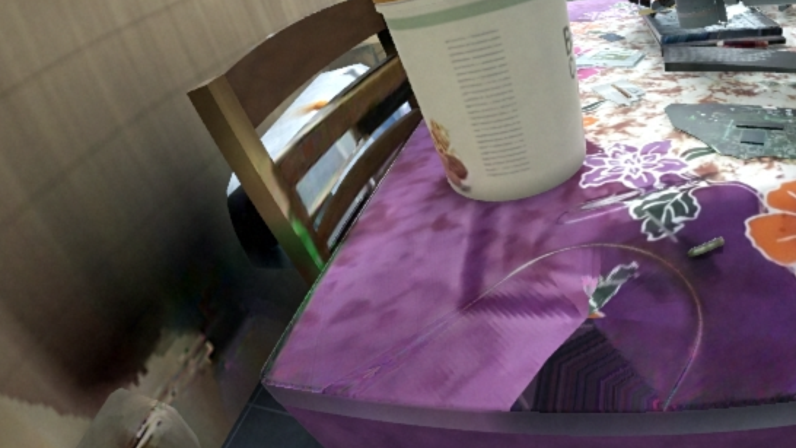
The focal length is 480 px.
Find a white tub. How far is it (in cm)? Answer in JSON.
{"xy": [492, 72], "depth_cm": 37.2}
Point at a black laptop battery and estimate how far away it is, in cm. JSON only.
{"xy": [758, 59], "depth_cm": 54.1}
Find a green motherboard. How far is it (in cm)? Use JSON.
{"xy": [754, 129], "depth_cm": 41.9}
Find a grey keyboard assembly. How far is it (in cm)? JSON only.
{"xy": [766, 24], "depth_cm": 61.6}
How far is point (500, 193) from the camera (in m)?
0.447
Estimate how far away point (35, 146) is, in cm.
80.0
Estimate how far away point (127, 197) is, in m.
1.050
